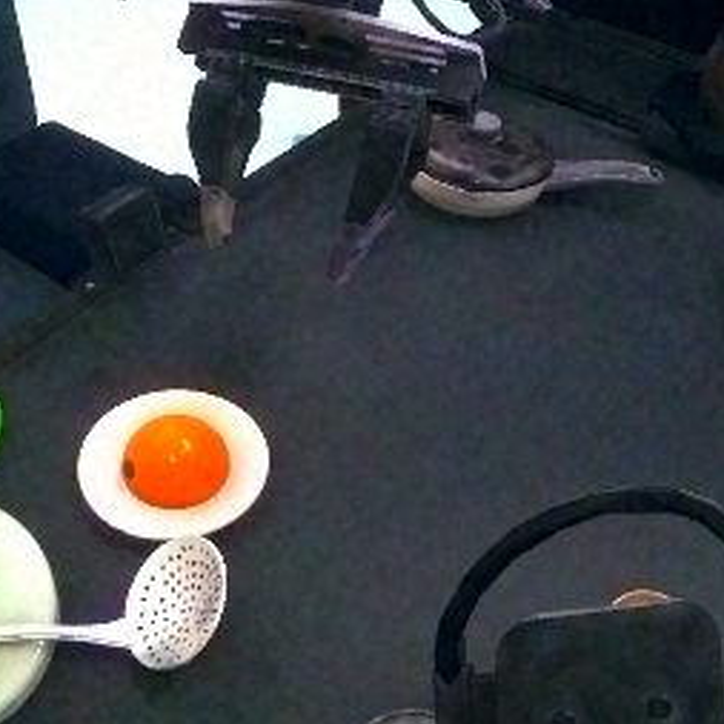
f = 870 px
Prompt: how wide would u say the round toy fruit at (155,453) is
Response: Around 2.2 in, I'd say.

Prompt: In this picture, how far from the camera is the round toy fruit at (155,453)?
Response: It's 16.3 in away.

